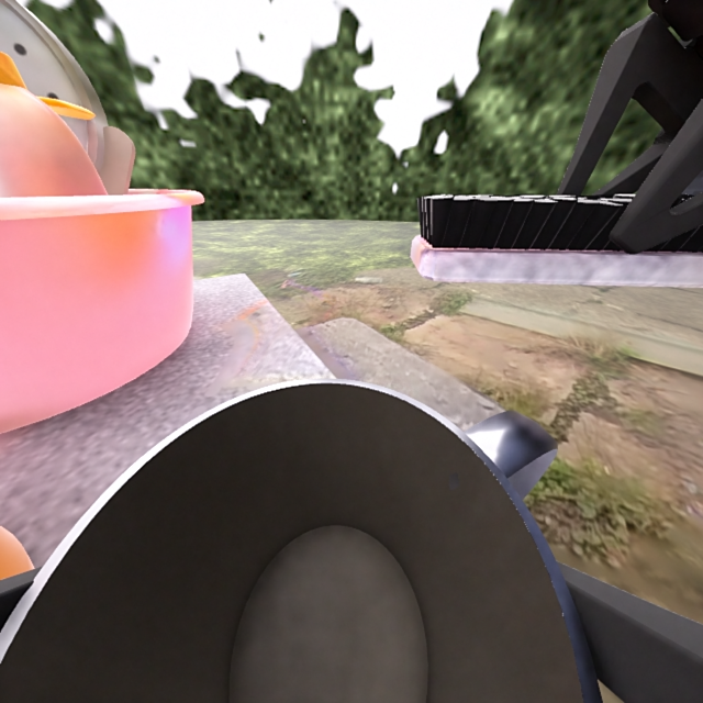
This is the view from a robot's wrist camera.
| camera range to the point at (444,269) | 11 centimeters |
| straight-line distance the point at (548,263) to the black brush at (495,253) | 2 centimeters |
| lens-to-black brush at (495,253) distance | 11 centimeters |
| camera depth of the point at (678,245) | 11 centimeters |
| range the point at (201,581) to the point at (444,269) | 14 centimeters |
